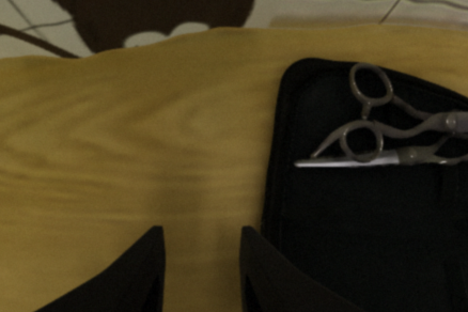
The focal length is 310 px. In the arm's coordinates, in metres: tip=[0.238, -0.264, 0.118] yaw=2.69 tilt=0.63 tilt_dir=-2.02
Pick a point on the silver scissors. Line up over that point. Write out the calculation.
Silver scissors: at (448, 119)
Going straight down, the gripper lands at: (204, 226)
Gap right in the image ≈ 0.154 m
Gap up in the image ≈ 0.055 m
Image right, in the arm's axes = (cos(yaw), sin(yaw)) = (cos(2.69), sin(2.69)) = (-0.900, 0.436)
Image up, in the arm's axes = (-sin(yaw), cos(yaw)) = (-0.436, -0.900)
Move = gap right × image right + gap up × image up = 0.154 × (-0.900, 0.436) + 0.055 × (-0.436, -0.900) = (-0.163, 0.018) m
Goal = tip + move = (0.238, -0.264) + (-0.163, 0.018) = (0.075, -0.246) m
Length of the move = √((-0.163)² + 0.018²) = 0.164 m
Already lined up (within 0.02 m)? 0.164 ≥ 0.02, so no
